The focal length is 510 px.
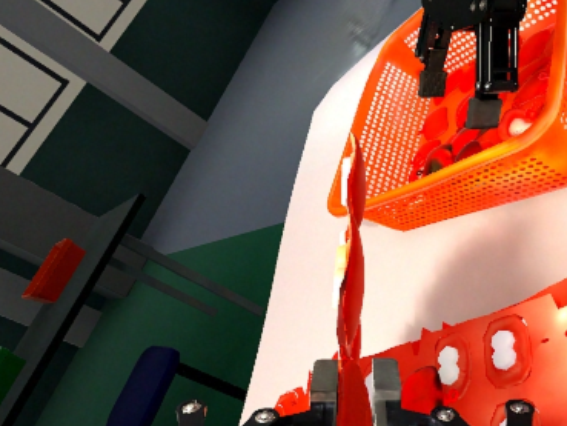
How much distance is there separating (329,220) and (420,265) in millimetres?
226

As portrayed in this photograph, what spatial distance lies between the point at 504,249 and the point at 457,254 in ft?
0.179

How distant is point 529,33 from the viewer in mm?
558

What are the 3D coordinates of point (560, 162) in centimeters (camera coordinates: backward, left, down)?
(-37.7, -21.6, -4.0)

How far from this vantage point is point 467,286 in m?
0.448

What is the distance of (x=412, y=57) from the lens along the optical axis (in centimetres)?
66.4

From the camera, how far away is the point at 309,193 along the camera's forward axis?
830 millimetres

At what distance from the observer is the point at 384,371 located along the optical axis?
0.148 meters

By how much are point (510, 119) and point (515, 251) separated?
144 millimetres

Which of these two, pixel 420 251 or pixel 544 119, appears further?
pixel 420 251

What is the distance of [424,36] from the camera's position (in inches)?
13.68

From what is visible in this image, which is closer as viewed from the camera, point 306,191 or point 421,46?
point 421,46

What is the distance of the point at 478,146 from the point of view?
0.489 m

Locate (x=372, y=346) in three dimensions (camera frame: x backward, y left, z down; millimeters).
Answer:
(-511, -91, 135)

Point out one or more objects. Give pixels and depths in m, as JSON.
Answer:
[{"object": "orange basket", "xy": [544, 148], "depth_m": 0.364}]

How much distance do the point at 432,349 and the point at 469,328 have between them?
3.4 centimetres

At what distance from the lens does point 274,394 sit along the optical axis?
608 mm

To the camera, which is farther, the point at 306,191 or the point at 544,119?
the point at 306,191
